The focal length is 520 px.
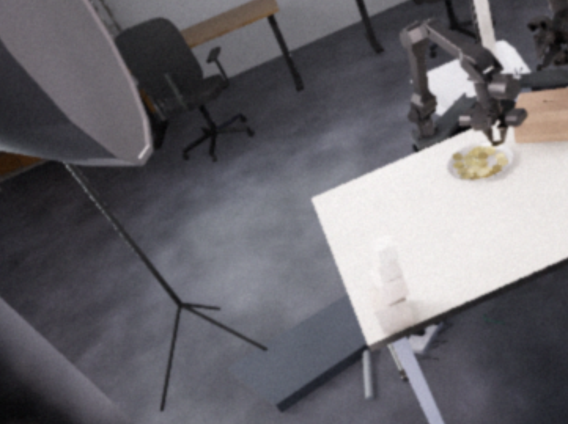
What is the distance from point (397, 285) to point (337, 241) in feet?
1.42

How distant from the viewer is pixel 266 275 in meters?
2.82

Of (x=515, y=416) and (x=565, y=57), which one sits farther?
(x=515, y=416)

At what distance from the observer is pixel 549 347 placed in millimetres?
1782

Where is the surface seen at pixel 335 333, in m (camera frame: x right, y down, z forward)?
(0.225, 0.516, 2.204)

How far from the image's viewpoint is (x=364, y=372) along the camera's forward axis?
203.0cm

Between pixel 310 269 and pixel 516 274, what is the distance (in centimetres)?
159.9

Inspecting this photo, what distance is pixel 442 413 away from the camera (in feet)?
5.83

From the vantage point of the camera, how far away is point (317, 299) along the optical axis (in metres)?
2.51

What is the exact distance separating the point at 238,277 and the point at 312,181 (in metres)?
0.85

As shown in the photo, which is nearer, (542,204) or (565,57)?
(542,204)

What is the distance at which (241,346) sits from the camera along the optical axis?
248.1 cm

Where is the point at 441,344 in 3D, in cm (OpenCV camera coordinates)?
(62.2, 52.5, 199.9)

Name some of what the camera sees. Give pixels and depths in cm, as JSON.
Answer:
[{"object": "cube", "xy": [394, 318], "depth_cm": 117.0}, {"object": "brown cardboard box", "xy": [554, 116], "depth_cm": 142.5}]

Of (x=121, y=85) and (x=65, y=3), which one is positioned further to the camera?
(x=121, y=85)

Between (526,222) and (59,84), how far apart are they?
108.6cm

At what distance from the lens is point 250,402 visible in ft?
7.21

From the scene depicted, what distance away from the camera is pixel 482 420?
169.6 centimetres
